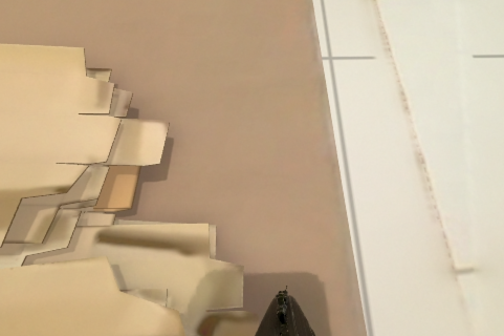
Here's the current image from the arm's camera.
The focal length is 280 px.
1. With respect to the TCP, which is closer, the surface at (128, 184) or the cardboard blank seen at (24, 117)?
the surface at (128, 184)
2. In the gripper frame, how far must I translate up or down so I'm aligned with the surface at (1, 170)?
up: 1.7 inches
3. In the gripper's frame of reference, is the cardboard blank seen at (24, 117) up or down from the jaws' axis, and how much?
up: 2.2 inches
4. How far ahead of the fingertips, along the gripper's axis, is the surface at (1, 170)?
0.6 inches
